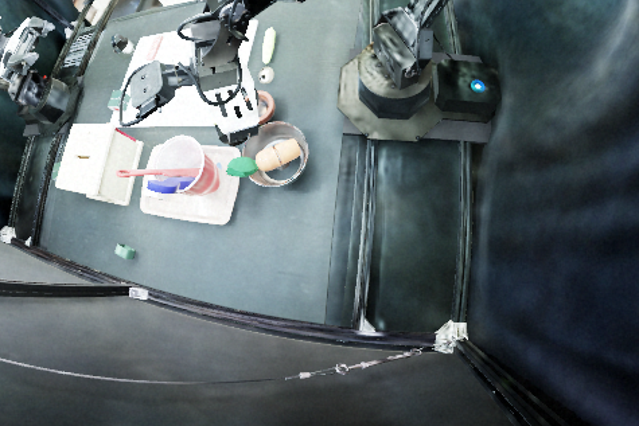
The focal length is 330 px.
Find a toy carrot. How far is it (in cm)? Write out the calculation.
Pixel: (245, 164)
Edge pixels: (227, 172), (276, 156)
Span in the image = √((276 − 227)² + (172 − 156)²) = 52 px
True span ≈ 8.8 cm
Depth = focal length × true span / span in the image = 330 × 8.8 / 52 = 55.8 cm
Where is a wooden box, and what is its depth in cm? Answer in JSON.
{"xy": [90, 174], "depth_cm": 56.0}
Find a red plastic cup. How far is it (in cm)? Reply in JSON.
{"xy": [205, 183], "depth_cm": 53.8}
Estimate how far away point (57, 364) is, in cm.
19.2
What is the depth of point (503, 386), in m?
0.203
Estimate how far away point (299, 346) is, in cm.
43.4
